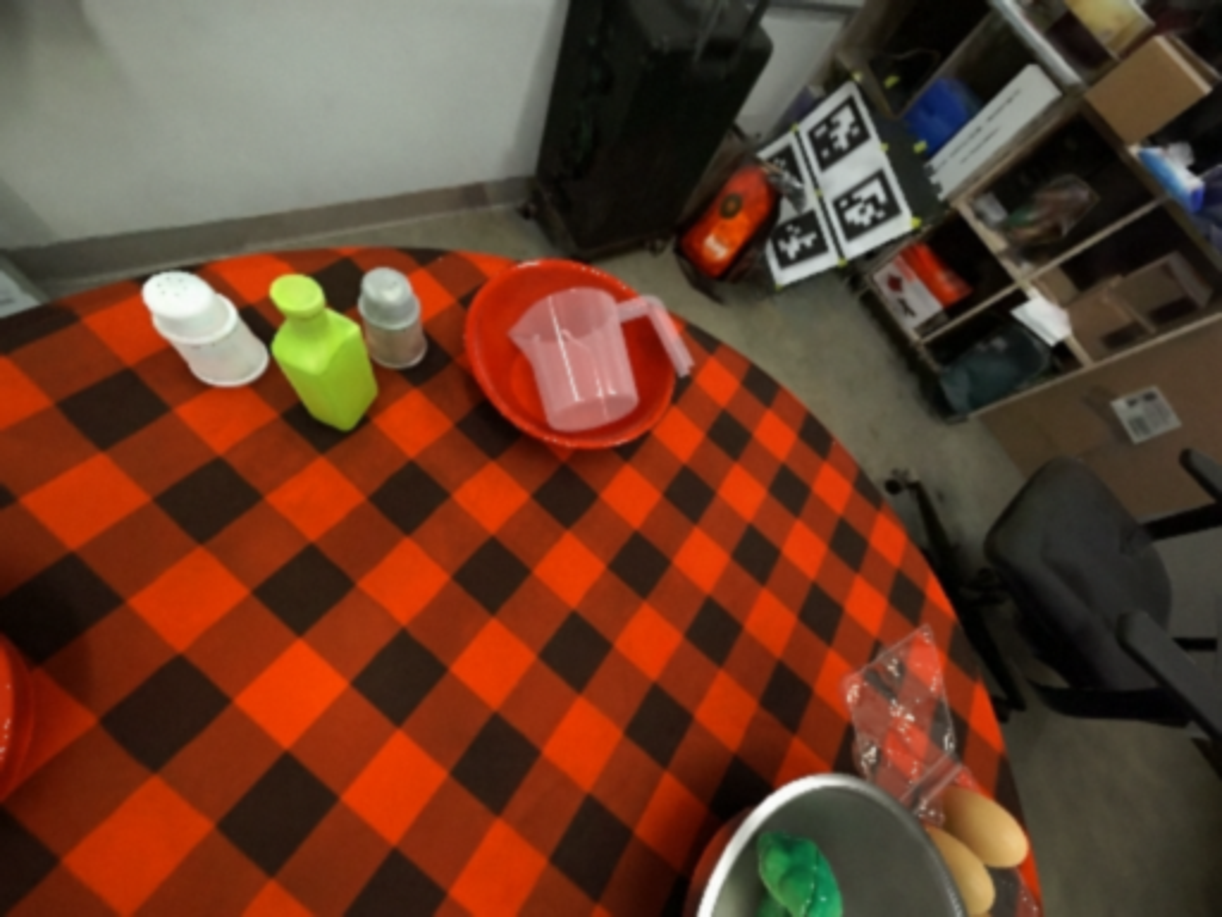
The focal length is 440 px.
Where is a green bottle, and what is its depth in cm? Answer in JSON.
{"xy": [321, 347], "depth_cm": 23.2}
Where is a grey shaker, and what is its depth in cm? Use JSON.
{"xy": [397, 337], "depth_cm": 30.3}
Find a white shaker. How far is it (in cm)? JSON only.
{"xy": [177, 309], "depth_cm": 23.3}
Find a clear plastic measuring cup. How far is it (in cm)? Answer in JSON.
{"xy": [585, 371], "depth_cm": 30.1}
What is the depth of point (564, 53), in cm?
103.0
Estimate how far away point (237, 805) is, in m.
0.23
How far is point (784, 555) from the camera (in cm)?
39.7
